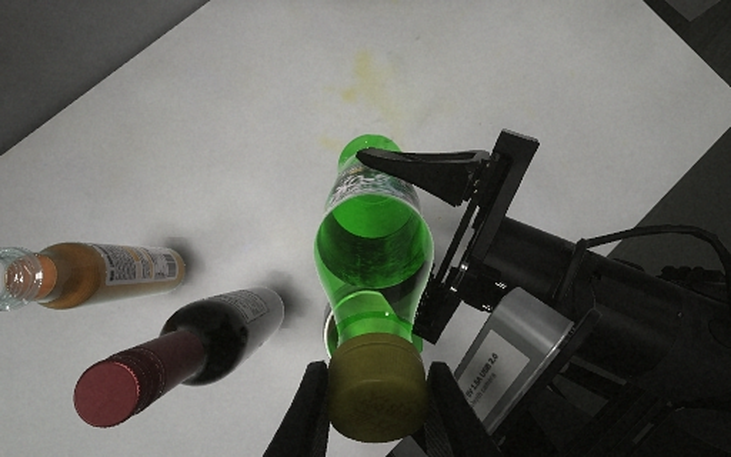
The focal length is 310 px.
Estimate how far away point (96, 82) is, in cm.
39.4
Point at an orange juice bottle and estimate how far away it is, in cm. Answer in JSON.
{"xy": [43, 273], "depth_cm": 20.5}
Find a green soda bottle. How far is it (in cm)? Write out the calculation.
Location: (383, 214)
Edge pixels: (314, 246), (433, 242)
Size in the image = sqrt((433 - 314)**2 + (246 - 242)**2) = 119 px
Real size ~ 5.8 cm
Distance from the camera = focal length * real size / size in the image = 310 * 5.8 / 119 = 15.1 cm
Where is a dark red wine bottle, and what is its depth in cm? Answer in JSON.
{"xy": [196, 353], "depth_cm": 18.7}
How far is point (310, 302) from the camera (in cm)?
37.7
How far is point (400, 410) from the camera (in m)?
0.09
